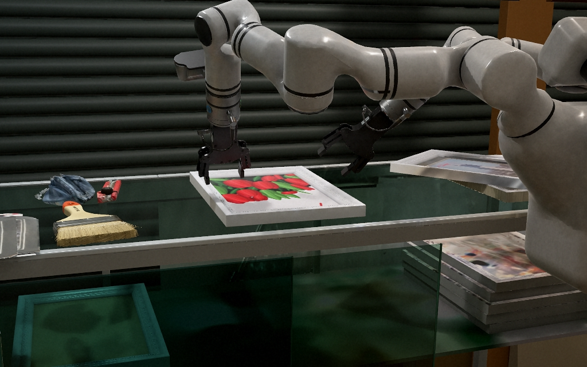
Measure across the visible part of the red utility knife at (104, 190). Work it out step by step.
Physical size ≈ 4.5 cm
Endpoints: (96, 192), (119, 189)
Apparent size = √((119 − 96)² + (192 − 189)²) = 23 px
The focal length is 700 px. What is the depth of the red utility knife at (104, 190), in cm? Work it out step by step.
Depth = focal length × physical size ÷ apparent size = 700 × 4.5 ÷ 23 = 137.0 cm
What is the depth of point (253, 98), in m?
3.122
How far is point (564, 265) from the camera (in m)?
1.027
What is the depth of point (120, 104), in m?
2.939
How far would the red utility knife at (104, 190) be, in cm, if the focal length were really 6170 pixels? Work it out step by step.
Depth = focal length × physical size ÷ apparent size = 6170 × 4.5 ÷ 23 = 1207.2 cm
